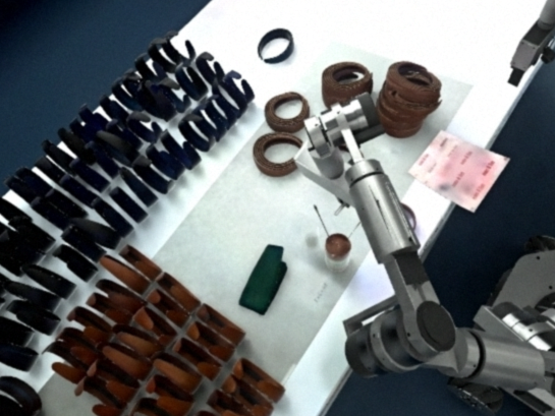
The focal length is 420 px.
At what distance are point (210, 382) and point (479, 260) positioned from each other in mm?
1309

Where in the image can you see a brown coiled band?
(279,128)

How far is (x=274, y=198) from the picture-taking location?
48.53 inches

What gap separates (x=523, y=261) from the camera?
146.2 centimetres

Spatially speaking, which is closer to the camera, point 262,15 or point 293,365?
point 293,365

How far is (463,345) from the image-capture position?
0.501 metres

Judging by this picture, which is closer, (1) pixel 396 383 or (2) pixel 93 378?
(2) pixel 93 378

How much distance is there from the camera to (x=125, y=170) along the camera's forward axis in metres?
1.182

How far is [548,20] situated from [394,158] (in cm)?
49.0

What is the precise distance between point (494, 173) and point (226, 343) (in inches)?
34.07

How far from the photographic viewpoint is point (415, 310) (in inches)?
17.35

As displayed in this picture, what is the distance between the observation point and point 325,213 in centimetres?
118.8

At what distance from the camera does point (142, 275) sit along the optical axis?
1.185 m

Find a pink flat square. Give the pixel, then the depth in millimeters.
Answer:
[437, 170], 1192 millimeters

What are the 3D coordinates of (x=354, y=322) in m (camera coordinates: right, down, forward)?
(0.101, 0.150, 0.542)

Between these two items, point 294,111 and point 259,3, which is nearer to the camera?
point 294,111

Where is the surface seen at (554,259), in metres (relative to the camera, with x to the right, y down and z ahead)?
(0.983, 0.184, 1.449)

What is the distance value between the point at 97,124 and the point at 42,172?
23.4 cm

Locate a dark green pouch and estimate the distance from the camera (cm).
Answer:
(255, 296), 109.3 cm

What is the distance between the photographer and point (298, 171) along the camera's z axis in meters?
1.263
